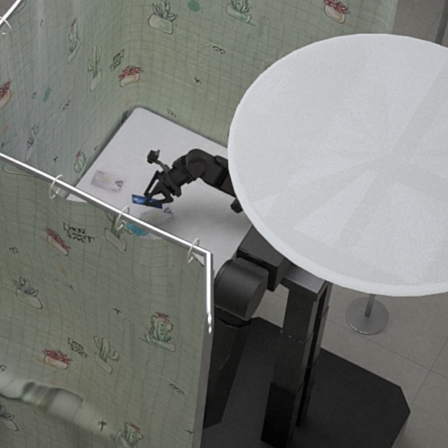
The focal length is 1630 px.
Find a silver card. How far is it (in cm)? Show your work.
Location: (105, 179)
Opposite edges: (94, 176), (121, 185)
Size in the image = √((121 - 94)² + (185 - 176)²) = 28 px
Real size ≈ 8.5 cm
Distance = focal length × real size / size in the image = 1630 × 8.5 / 28 = 494.8 cm
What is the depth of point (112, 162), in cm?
473.1
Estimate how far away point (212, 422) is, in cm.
413.5
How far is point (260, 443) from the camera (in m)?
4.769
